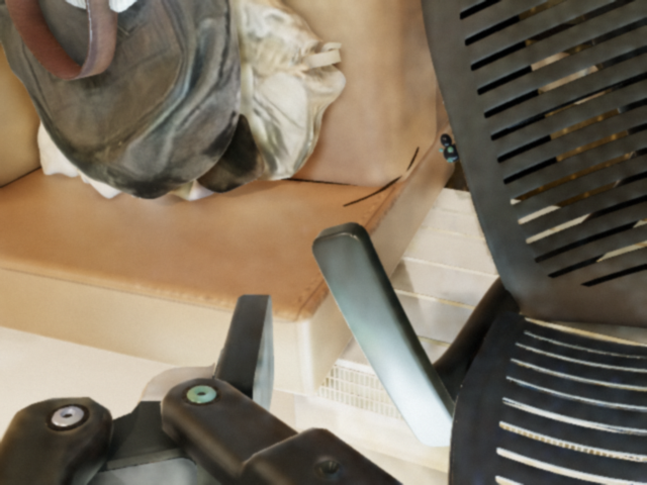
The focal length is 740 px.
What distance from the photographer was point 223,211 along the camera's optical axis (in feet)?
2.949

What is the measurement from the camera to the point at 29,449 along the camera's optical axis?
98 millimetres

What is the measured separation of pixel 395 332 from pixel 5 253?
1.578 ft

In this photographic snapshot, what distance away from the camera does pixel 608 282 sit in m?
0.830

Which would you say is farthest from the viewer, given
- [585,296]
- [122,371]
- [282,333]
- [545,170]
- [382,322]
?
[122,371]

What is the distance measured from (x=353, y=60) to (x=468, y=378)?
373mm

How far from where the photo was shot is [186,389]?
112 mm

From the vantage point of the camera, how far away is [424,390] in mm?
662

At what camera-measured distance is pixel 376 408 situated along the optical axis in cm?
83.7

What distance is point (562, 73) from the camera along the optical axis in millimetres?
728

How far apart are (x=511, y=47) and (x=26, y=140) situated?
66.2 cm

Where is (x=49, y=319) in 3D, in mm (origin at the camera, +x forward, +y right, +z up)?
(858, -317, -89)

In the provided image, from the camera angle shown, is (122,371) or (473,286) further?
(122,371)

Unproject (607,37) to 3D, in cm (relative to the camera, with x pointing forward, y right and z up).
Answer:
(73.9, 28.2, 20.4)

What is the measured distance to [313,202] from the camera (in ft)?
2.968

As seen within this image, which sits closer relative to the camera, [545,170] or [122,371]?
[545,170]

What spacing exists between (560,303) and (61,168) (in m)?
0.669
